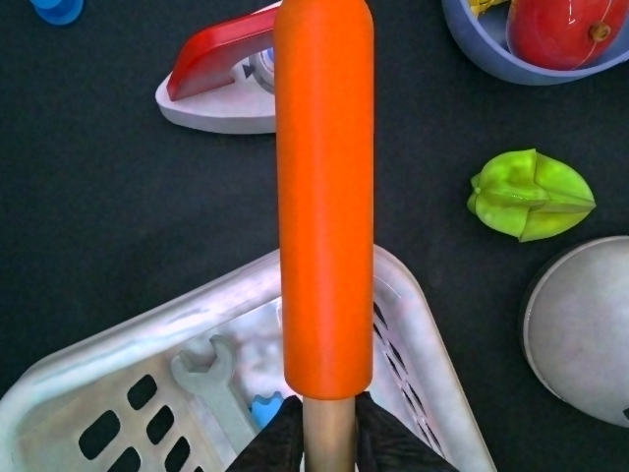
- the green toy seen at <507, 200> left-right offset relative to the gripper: Right by 4 inches
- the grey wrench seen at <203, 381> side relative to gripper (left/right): Left
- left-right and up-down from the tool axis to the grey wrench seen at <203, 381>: Left by 3 inches and down by 4 inches
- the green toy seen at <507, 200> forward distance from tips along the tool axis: 5 inches
